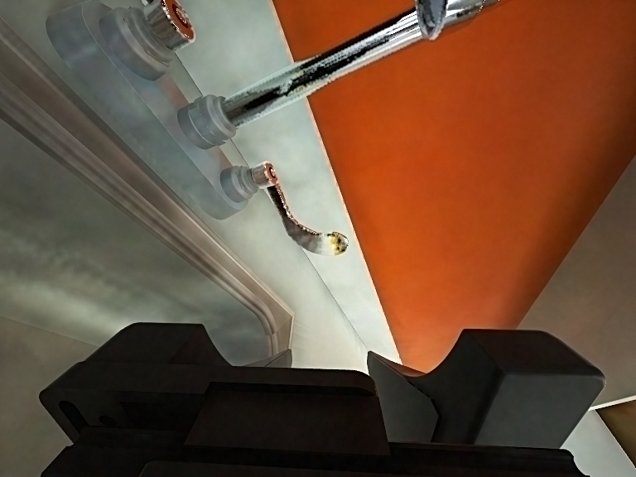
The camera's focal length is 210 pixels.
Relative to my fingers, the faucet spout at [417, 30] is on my right.
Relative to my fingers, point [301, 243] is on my left.
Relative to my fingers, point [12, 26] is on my left.
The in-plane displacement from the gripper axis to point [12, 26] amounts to 15.8cm to the left and 19.0cm up.
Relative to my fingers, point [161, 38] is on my left.
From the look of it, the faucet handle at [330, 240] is 21.4cm from the camera.
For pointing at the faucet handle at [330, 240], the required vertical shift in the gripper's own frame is up.
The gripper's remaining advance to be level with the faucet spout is 4.6cm.
